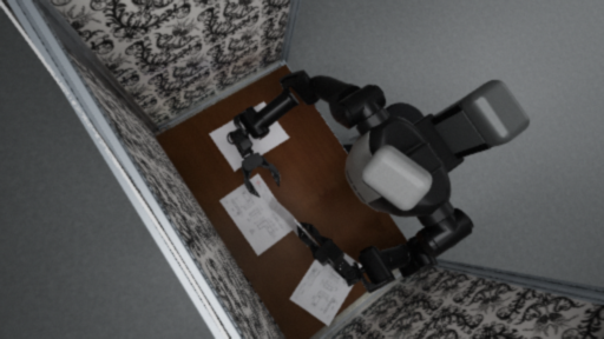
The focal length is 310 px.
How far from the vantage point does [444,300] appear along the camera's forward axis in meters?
1.141

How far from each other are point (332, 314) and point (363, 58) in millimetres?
1902

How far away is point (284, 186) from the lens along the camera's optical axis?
1423 millimetres

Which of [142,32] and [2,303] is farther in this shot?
[2,303]

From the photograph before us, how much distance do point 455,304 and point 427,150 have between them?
0.635 m

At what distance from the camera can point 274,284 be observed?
1342 millimetres

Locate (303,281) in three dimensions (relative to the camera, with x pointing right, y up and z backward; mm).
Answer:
(8, -493, -1361)

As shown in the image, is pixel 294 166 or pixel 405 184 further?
pixel 294 166

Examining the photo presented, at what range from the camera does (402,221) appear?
2.268 metres

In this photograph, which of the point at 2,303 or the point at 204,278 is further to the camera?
the point at 2,303

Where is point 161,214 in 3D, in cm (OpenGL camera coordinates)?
(-20.7, -6.7, -45.6)

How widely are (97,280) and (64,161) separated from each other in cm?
77.5

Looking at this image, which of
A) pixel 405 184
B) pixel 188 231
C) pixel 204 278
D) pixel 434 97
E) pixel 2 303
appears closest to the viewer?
pixel 204 278

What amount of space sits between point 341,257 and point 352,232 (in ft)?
1.549

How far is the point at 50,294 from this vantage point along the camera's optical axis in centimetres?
183.0

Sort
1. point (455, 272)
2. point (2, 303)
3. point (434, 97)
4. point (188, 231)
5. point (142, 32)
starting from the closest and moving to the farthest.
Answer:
point (188, 231) < point (142, 32) < point (455, 272) < point (2, 303) < point (434, 97)

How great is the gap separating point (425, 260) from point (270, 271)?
633 millimetres

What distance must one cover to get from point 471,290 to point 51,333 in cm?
222.7

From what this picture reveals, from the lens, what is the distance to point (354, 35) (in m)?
2.472

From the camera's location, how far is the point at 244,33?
1.198 meters

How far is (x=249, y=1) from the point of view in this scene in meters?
1.048

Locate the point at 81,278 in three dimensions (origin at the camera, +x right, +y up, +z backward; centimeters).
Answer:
(-132.4, -65.7, -187.2)

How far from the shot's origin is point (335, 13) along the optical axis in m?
2.479
